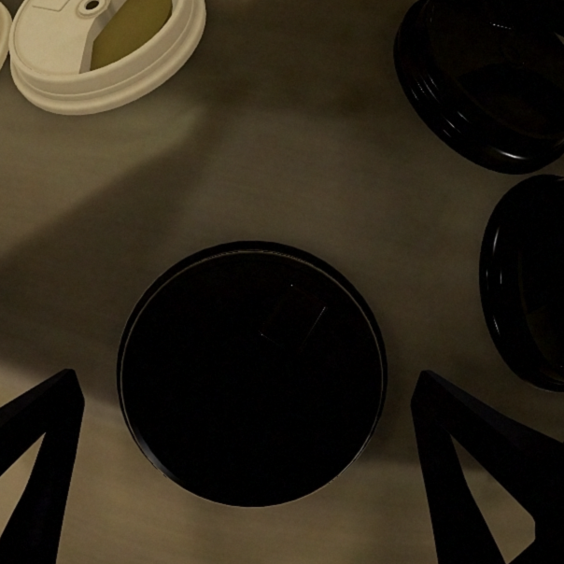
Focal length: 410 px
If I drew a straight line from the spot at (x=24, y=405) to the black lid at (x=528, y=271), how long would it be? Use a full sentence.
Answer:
The estimated distance from the black lid at (x=528, y=271) to the spot at (x=24, y=405) is 17.0cm.
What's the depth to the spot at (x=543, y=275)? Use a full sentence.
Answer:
The depth of the spot at (x=543, y=275) is 14.1cm.
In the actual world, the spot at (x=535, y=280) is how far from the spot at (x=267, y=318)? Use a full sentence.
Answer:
The spot at (x=267, y=318) lies at a distance from the spot at (x=535, y=280) of about 10.8cm.
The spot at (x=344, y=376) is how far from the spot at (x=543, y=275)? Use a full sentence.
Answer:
The straight-line distance between the spot at (x=543, y=275) and the spot at (x=344, y=376) is 9.4cm.
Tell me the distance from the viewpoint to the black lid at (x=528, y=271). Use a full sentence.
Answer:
The black lid at (x=528, y=271) has a depth from the camera of 14.1cm.
